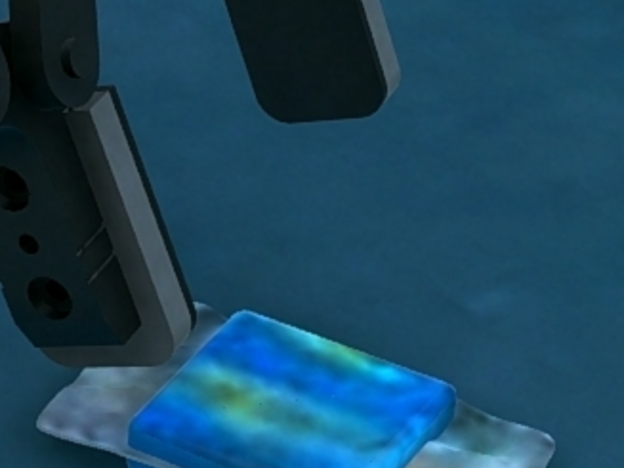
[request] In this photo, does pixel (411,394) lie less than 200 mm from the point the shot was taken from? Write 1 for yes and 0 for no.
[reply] 0
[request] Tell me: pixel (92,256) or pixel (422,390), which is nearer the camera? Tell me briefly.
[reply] That's pixel (92,256).
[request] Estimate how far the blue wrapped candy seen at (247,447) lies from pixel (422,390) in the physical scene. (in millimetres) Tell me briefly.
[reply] I get 30 mm.
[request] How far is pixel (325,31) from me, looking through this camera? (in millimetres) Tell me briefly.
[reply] About 371 mm.
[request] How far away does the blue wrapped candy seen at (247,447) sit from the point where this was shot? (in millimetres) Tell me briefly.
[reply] Roughly 356 mm from the viewpoint.
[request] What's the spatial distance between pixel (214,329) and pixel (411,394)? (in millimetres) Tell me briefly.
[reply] Around 35 mm.
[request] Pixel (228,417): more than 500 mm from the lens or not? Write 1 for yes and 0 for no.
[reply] 0
